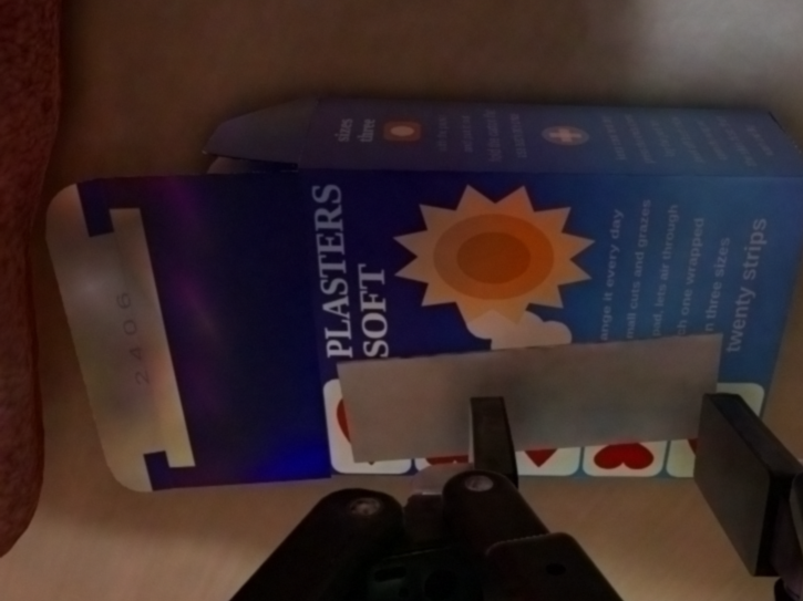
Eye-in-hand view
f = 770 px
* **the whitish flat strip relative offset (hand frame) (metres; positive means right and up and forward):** -0.012, 0.004, 0.005
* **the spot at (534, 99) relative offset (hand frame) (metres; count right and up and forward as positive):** -0.015, 0.068, 0.032
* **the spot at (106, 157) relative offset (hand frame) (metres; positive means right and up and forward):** -0.115, 0.055, 0.032
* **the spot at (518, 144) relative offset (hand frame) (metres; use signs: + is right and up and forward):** -0.020, 0.060, 0.010
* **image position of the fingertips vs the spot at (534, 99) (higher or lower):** lower
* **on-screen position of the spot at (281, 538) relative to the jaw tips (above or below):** below
